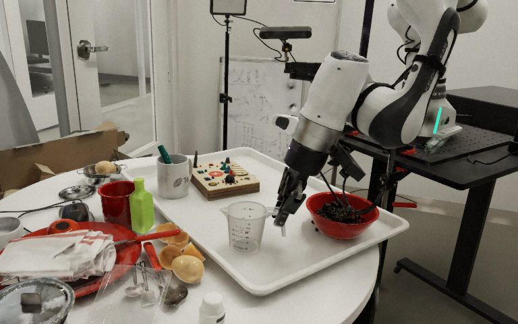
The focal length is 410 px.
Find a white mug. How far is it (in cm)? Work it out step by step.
Pixel: (166, 173)
Edges: (174, 153), (174, 199)
Size in pixels = 199 − 153 = 46 px
Physical size ≈ 12.5 cm
Depth = focal length × physical size / size in pixels = 410 × 12.5 / 46 = 111.4 cm
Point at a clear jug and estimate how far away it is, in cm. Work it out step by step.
Pixel: (249, 212)
Edges: (239, 253), (251, 201)
Size in pixels = √((251 − 239)² + (253 − 201)²) = 53 px
Physical size ≈ 11.1 cm
Depth = focal length × physical size / size in pixels = 410 × 11.1 / 53 = 85.9 cm
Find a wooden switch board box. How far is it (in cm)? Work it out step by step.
Pixel: (214, 187)
Edges: (193, 183), (249, 173)
Size in pixels = √((249 − 193)² + (183 − 173)²) = 57 px
Physical size ≈ 15.8 cm
Depth = focal length × physical size / size in pixels = 410 × 15.8 / 57 = 113.6 cm
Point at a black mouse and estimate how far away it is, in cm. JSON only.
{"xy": [75, 210], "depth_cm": 89.6}
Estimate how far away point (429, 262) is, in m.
2.14
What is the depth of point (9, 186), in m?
1.39
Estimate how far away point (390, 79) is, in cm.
249.6
